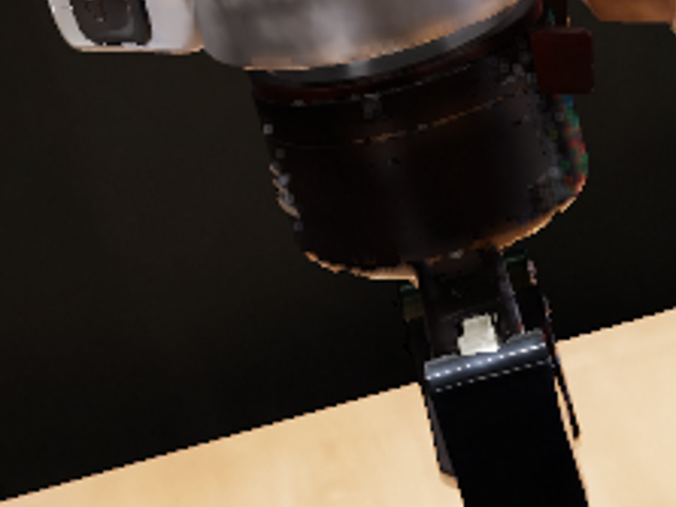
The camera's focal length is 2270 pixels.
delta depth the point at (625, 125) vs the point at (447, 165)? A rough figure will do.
78 centimeters.
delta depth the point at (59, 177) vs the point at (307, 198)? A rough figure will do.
68 centimeters.
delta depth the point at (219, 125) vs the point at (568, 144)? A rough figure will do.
70 centimeters.
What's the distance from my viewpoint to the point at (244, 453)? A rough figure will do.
119 centimeters.
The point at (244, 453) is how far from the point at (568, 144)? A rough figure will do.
68 centimeters.
